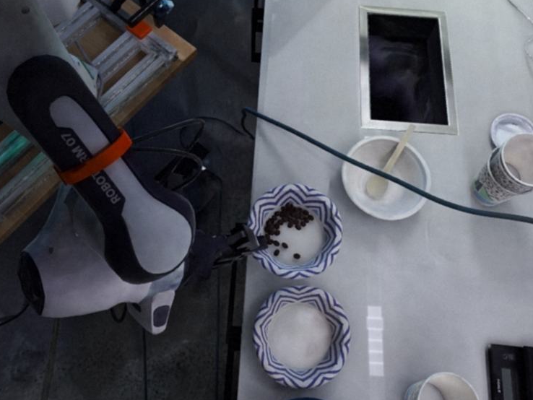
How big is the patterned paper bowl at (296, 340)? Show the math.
True size ≈ 15.2 cm
Opposite edges: (252, 337), (350, 337)
Size in pixels = 350 - 252 = 98 px
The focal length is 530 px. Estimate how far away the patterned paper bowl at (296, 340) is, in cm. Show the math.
Depth = focal length * true size / size in pixels = 530 * 15.2 / 98 = 82.2 cm
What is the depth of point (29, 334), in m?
1.626
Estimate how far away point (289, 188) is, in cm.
85.2
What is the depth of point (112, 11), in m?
1.171
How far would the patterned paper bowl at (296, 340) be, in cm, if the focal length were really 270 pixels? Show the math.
Depth = focal length * true size / size in pixels = 270 * 15.2 / 98 = 41.9 cm
